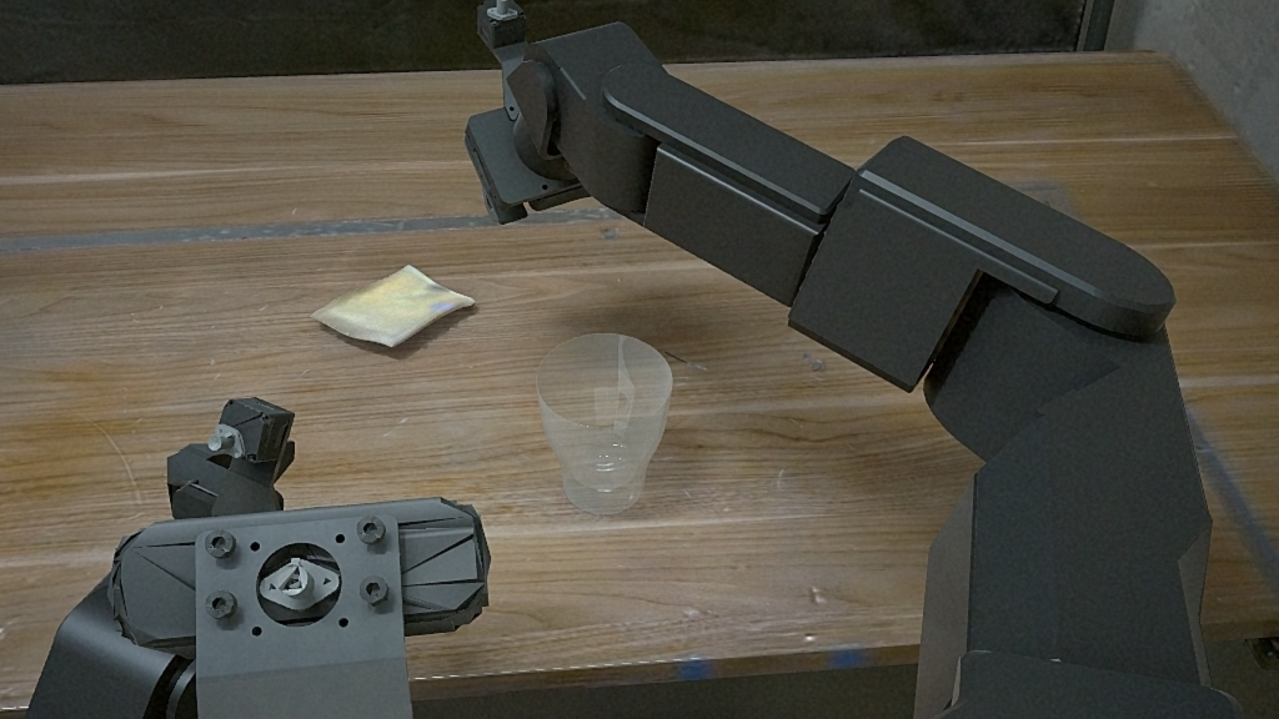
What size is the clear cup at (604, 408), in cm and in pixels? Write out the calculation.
True size ≈ 12.6 cm
Edge pixels: (604, 333), (604, 513)
Size in the image = 513 − 333 = 180 px
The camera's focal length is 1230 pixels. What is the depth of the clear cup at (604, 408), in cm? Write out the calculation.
Distance = focal length × true size ÷ size in the image = 1230 × 12.6 ÷ 180 = 86.1 cm
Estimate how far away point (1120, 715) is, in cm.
35.0
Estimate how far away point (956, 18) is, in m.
1.357
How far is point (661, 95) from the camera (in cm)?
67.7
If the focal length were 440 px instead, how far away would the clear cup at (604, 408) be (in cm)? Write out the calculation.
Distance = focal length × true size ÷ size in the image = 440 × 12.6 ÷ 180 = 30.8 cm
